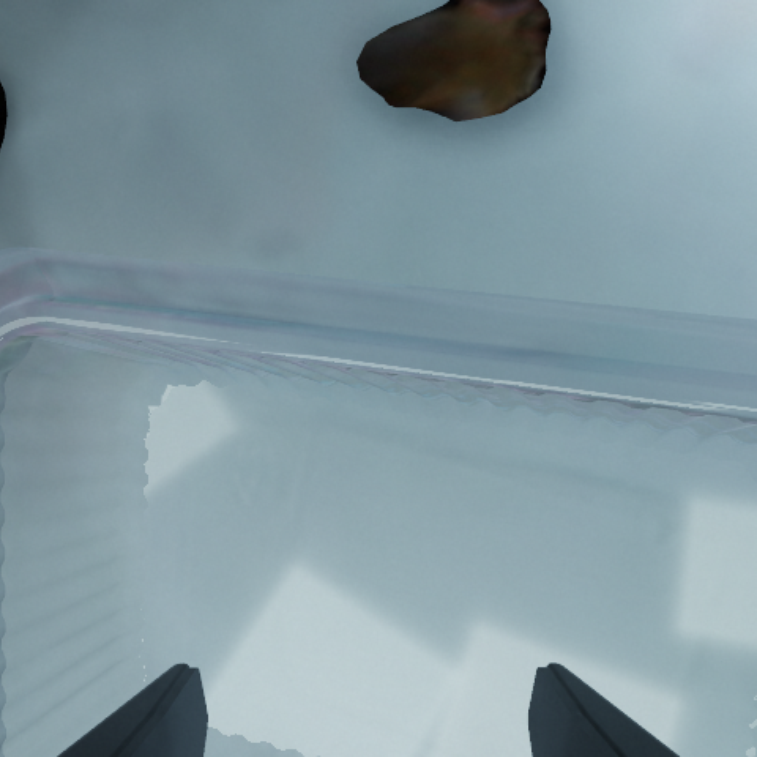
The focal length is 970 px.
> Determine the left-right offset of the spot at <270, 246> from the fingertips. Answer in centimetres.
2.1 centimeters left.
> Which side of the fingers is the spot at <541, 177> on, and how far over, in centimetres?
3.4 centimeters right.
> What forward advance puts the fingertips level with the spot at <541, 177>, in centimetres?
About 10.6 centimeters.
> Report the distance the spot at <270, 246> lies ahead of the fingertips along the gripper's heading. Answer in centimetres.
About 11.4 centimeters.
